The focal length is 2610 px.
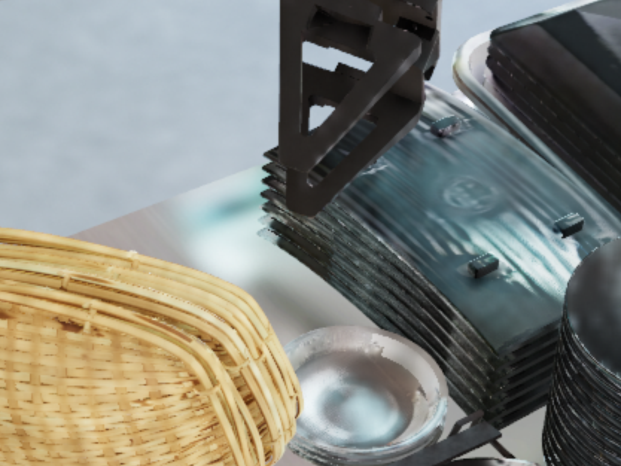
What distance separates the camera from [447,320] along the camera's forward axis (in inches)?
58.09

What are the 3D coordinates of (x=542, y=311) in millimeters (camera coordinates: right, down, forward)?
(130, 44, 1462)

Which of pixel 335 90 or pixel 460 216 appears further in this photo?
pixel 460 216

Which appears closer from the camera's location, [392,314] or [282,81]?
[282,81]

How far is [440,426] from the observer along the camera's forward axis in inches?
57.11

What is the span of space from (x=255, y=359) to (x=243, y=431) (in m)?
0.031

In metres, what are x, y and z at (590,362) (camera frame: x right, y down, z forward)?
(0.145, 0.067, 1.352)

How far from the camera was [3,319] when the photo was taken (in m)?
1.085

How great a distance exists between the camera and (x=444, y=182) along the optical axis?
1528 millimetres

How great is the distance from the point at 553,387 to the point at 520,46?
321 millimetres

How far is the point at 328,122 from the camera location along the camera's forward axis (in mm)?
1180

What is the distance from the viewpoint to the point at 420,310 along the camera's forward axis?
1493 mm

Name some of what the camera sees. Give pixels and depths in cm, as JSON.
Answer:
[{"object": "round shallow dish", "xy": [383, 407], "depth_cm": 147.4}, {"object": "tan wicker basket", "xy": [189, 377], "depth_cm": 107.2}]

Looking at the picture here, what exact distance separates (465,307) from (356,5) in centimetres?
32.0

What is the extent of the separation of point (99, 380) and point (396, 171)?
496 millimetres

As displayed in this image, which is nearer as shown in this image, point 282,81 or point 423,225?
point 282,81

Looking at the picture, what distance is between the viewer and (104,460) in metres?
1.090

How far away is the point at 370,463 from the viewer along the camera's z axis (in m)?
1.430
